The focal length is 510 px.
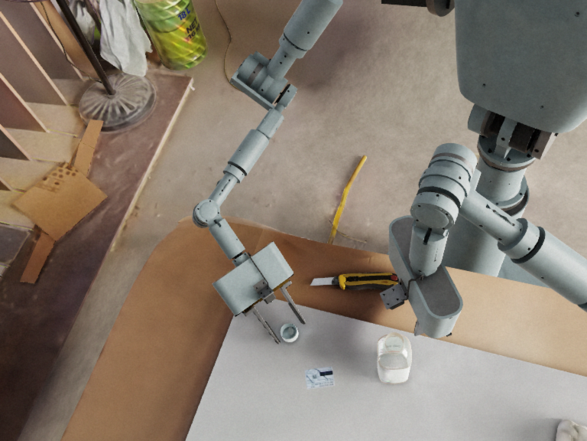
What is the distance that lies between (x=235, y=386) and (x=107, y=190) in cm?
166.6

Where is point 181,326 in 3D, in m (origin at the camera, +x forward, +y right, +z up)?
(1.222, -0.267, -0.252)

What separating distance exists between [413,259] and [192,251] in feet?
2.679

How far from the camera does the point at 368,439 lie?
3.309 ft

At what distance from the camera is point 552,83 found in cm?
79.7

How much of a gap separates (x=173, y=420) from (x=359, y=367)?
0.415 m

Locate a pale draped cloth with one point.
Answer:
[135,73]

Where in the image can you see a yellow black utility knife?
(345, 280)

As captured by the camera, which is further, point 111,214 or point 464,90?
point 111,214

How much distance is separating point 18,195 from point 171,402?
1.847 meters

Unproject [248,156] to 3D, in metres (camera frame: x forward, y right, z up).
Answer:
(1.158, -0.101, 0.144)

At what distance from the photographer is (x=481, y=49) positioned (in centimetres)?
83.3

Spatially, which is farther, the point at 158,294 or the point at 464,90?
the point at 158,294

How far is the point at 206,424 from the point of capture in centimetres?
106.7

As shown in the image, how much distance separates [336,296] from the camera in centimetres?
119.3

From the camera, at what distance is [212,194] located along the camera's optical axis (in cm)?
113.8

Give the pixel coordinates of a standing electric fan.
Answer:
(130, 107)

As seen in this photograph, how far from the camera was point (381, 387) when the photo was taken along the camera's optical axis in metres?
1.056

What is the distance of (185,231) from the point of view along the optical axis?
1449 mm

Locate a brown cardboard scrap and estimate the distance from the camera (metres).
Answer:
(79, 194), 2.467 metres

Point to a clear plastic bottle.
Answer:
(394, 365)

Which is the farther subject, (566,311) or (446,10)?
(566,311)
